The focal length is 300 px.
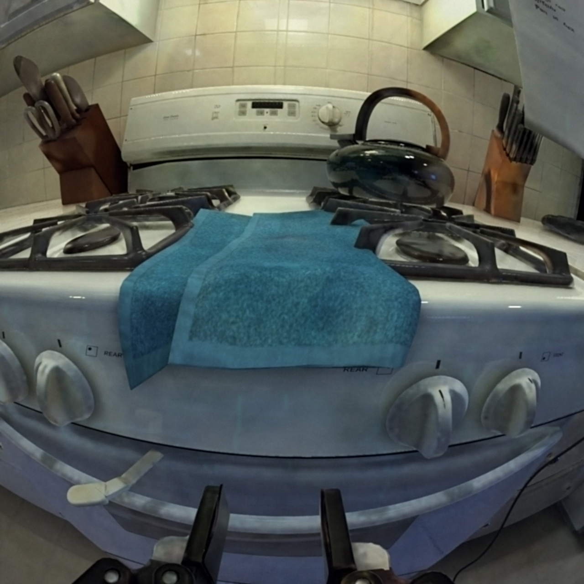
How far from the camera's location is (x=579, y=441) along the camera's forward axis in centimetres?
29.1

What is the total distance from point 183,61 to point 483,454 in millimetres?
982

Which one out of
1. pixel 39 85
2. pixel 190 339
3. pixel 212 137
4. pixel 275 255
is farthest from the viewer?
pixel 212 137

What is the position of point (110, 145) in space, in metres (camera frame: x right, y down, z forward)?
(-0.435, -0.351, 0.556)

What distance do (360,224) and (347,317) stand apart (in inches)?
7.80

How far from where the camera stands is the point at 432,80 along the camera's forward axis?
0.614 meters

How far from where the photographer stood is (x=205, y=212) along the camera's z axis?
0.353 m

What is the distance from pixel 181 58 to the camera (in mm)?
586

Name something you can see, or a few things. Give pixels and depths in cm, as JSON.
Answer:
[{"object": "orange brown knife block", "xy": [515, 142], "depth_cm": 42.0}, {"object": "dark green kettle", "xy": [401, 164], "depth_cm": 35.4}, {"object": "burner grate", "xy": [554, 259], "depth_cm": 21.9}, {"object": "blue towel", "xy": [238, 284], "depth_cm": 14.2}, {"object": "stove knob", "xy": [415, 422], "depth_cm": 15.9}]

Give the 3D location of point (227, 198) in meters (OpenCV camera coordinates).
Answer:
(-0.115, -0.167, 0.503)

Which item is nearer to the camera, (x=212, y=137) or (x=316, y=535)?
(x=316, y=535)

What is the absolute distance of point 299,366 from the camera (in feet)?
0.421

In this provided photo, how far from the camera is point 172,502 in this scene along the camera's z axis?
23.5 cm

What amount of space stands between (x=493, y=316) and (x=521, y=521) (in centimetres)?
117.9

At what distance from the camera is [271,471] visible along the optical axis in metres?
0.204

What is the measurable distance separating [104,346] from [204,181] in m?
0.575

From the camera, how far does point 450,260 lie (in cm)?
27.1

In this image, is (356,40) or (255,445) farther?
(356,40)
